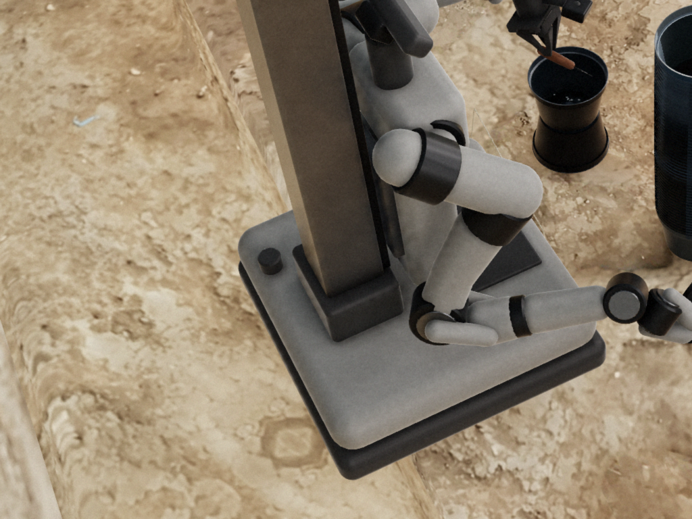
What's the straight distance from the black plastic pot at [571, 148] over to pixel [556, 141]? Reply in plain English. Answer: Best guess: 0.1 feet.
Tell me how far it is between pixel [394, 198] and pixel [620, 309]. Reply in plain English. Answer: My estimate is 1.2 feet.
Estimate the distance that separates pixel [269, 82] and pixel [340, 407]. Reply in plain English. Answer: It comes to 2.0 feet.
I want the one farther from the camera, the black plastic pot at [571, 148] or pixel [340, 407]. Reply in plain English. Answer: the black plastic pot at [571, 148]
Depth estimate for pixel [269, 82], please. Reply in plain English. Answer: I'd estimate 6.6 feet.
